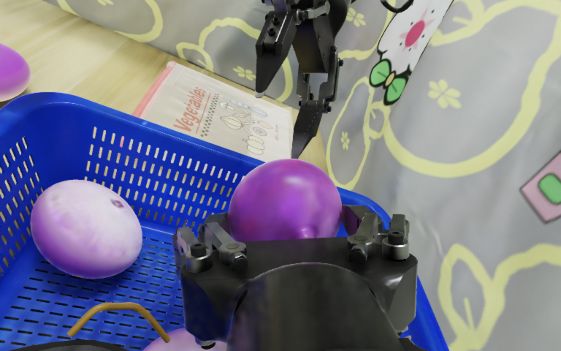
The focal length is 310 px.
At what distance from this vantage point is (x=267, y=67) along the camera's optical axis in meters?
0.207

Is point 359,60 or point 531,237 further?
point 359,60

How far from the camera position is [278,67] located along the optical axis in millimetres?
208

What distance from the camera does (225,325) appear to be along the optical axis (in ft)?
0.339

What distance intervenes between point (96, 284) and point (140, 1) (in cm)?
50.3

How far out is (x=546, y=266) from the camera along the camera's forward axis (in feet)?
0.695

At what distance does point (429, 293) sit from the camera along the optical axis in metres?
0.293

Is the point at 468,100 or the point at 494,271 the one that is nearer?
the point at 494,271

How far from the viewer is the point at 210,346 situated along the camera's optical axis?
0.407 ft

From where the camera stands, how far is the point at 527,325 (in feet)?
0.698

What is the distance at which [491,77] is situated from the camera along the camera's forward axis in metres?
0.298

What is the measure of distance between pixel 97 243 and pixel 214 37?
19.12 inches

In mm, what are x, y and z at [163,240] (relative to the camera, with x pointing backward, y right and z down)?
(-305, -116, 64)

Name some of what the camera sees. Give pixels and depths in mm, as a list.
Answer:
- blue plastic basket (47, 124): 241 mm

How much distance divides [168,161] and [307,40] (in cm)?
16.2

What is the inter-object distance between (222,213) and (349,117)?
1.286 feet

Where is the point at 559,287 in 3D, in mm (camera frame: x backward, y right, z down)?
(-202, 182, 73)

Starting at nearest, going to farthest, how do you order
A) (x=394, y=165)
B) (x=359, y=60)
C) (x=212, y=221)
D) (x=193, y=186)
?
(x=212, y=221) → (x=193, y=186) → (x=394, y=165) → (x=359, y=60)
